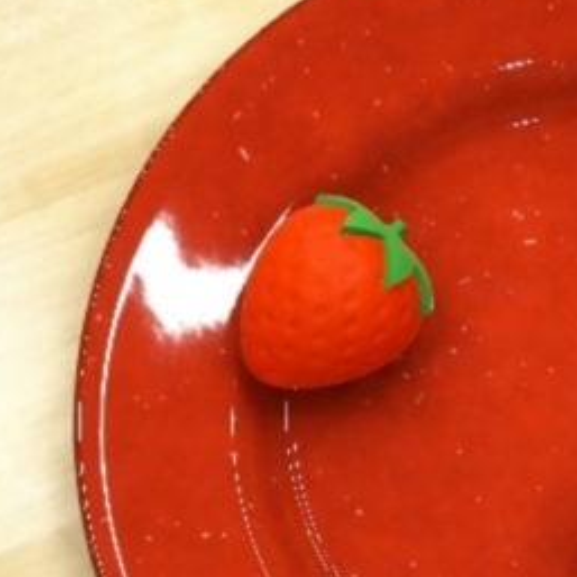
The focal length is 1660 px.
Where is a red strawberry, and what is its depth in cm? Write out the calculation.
Pixel: (313, 275)
Edges: (244, 291), (432, 291)
Span in pixels = 432 - 244 = 188 px
Physical span ≈ 4.5 cm
Distance from the camera = focal length * physical span / span in pixels = 1660 * 4.5 / 188 = 39.7 cm
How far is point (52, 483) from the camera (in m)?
0.416
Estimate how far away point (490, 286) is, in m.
0.424
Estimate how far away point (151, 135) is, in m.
0.443
